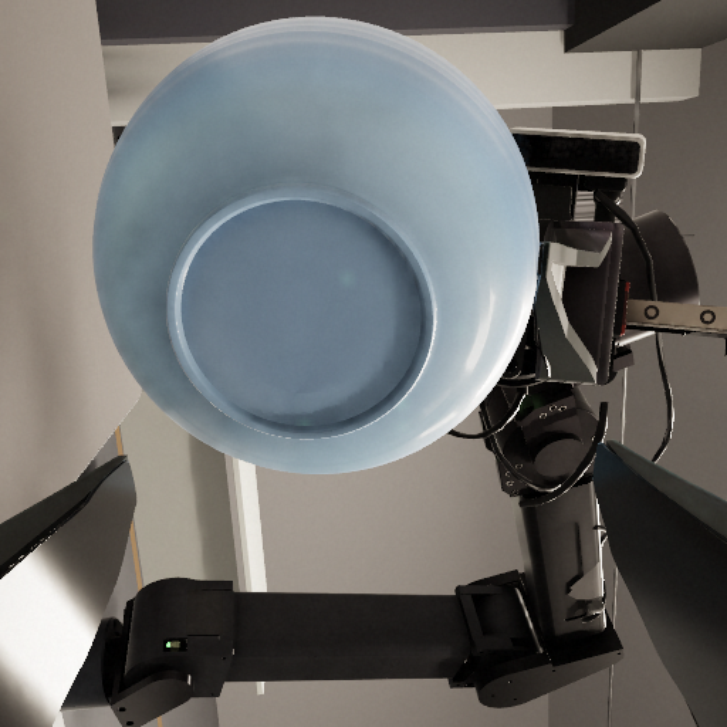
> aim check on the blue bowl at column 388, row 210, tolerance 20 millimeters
No.
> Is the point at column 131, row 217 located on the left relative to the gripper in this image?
Yes.
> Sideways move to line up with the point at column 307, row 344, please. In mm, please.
Just about 13 millimeters left.
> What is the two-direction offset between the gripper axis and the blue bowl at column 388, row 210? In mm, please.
Move the gripper 6 millimeters right and 39 millimeters up.
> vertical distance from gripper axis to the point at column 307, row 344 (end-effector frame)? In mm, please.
Looks like 7 millimeters up.
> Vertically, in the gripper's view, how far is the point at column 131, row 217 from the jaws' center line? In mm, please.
Around 35 millimeters up, I think.
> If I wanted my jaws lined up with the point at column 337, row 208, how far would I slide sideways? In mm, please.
I'd say 6 millimeters left.
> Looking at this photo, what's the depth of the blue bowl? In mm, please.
That's 154 millimeters.
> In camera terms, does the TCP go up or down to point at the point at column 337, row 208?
Up, as the camera sees it.
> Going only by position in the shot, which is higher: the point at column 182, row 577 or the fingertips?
In the shot, the fingertips appear higher than the point at column 182, row 577.
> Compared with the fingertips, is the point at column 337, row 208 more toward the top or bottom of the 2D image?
The point at column 337, row 208 is closer to the top edge than the fingertips.
